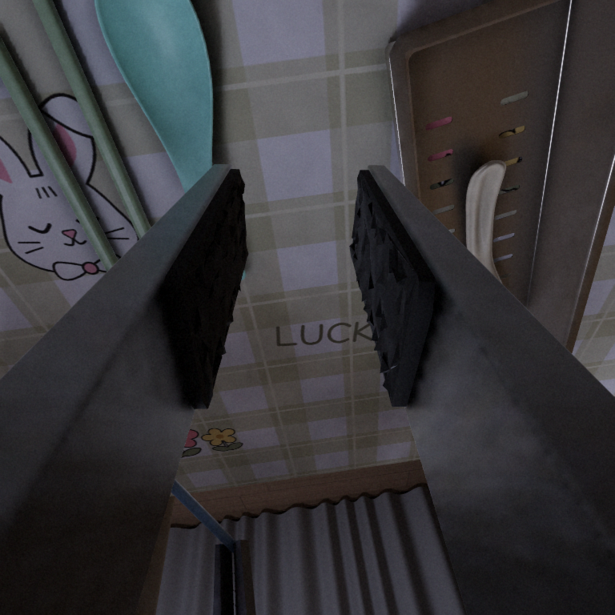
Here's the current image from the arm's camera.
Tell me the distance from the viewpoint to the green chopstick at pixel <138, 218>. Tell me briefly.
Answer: The green chopstick at pixel <138, 218> sits about 189 millimeters away.
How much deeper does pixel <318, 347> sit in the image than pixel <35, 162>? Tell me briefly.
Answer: 101 millimeters more distance.
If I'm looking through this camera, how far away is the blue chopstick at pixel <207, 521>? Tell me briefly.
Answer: 264 millimeters or so.
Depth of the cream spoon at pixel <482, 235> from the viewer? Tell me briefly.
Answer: Close to 218 millimeters.
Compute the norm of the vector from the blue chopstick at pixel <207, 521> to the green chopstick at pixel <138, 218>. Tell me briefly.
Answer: roughly 212 millimeters
